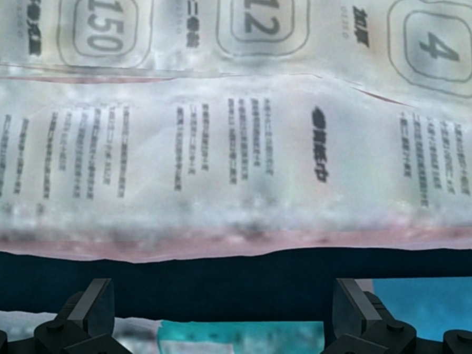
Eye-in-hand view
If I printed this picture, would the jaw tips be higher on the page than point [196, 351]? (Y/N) Y.
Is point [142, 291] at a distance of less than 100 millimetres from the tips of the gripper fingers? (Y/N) Y.
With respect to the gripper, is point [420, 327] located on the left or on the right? Right.
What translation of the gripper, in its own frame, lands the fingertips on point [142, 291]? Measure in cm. Left: 3.9 centimetres, down: 1.4 centimetres and forward: 3.7 centimetres.
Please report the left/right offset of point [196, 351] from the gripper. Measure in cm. Left: 1.2 centimetres.
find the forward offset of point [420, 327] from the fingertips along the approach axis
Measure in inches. 0.5 inches.
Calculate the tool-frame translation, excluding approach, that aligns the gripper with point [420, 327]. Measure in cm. Right: 8.5 centimetres and down: 2.0 centimetres.
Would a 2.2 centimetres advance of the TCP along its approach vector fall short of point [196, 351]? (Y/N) N.
